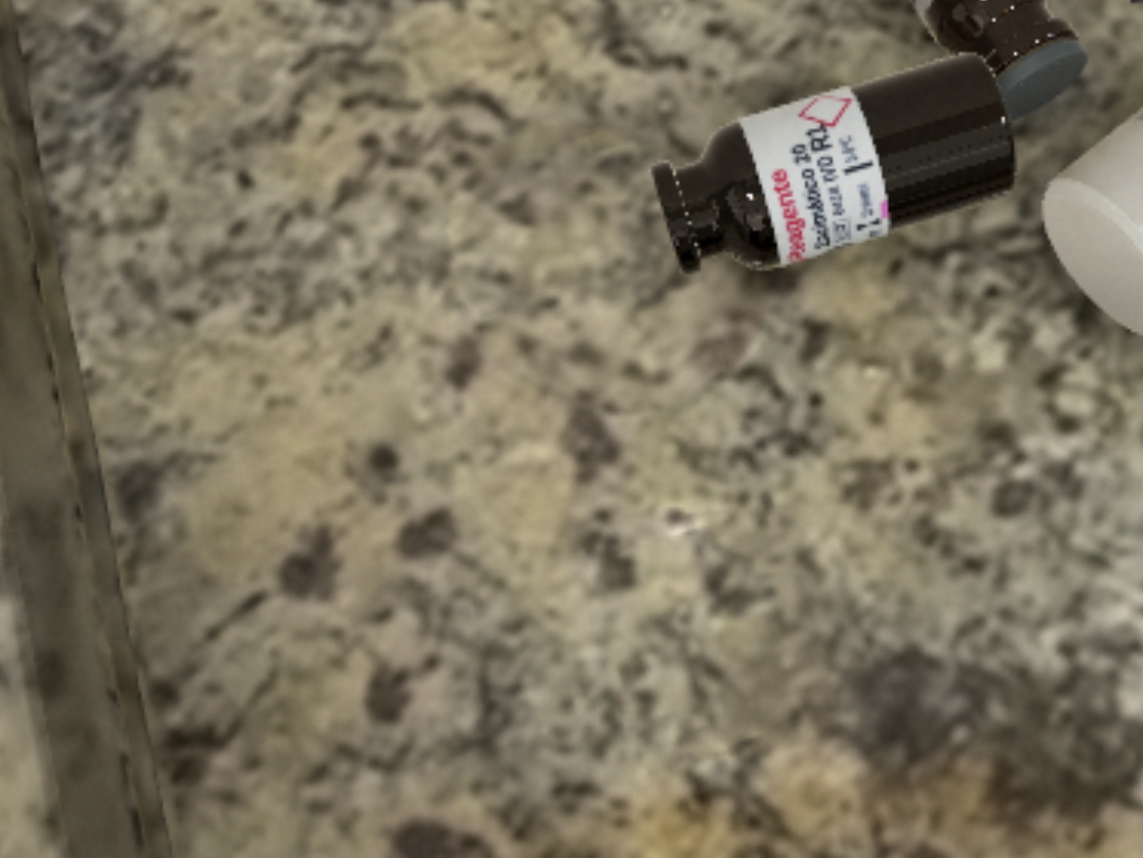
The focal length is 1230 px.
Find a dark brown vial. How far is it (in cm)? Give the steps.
Position in the image: (754, 192)
Edges: (665, 221), (1010, 117)
Apparent size = √((1010 − 665)² + (221 − 117)²) = 360 px
Real size ≈ 5.8 cm
Distance = focal length × real size / apparent size = 1230 × 5.8 / 360 = 19.8 cm
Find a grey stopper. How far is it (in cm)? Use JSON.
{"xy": [1061, 63], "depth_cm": 20.7}
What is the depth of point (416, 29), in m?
0.235
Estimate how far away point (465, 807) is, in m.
0.205
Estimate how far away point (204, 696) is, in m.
0.211
